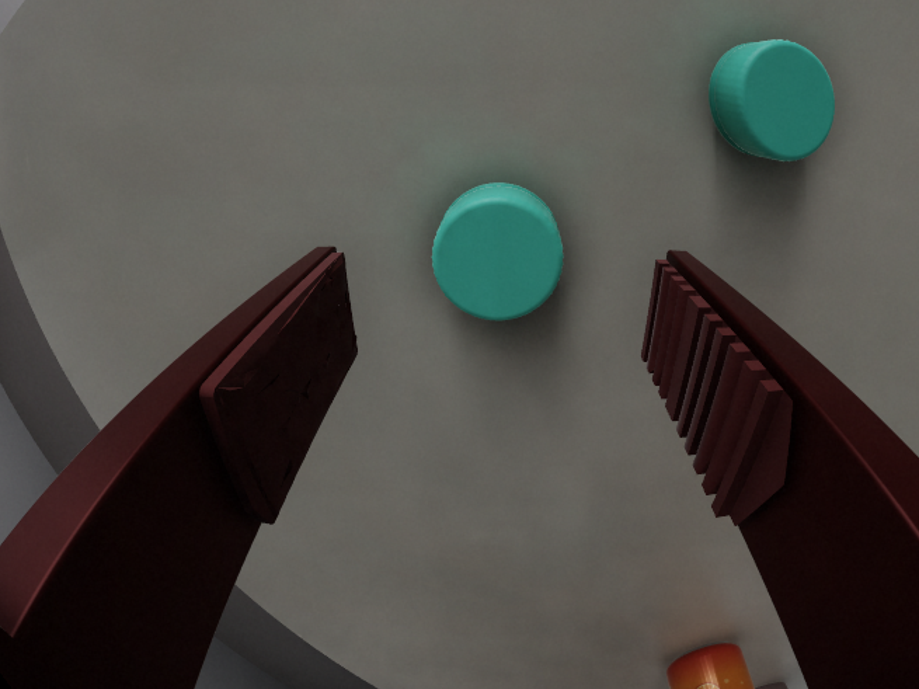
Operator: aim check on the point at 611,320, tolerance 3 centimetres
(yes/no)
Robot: no
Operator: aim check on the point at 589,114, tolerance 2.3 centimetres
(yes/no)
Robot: no
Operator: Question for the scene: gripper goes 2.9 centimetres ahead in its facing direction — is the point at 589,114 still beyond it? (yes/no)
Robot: yes
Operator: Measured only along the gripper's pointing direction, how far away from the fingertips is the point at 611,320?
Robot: ~44 millimetres
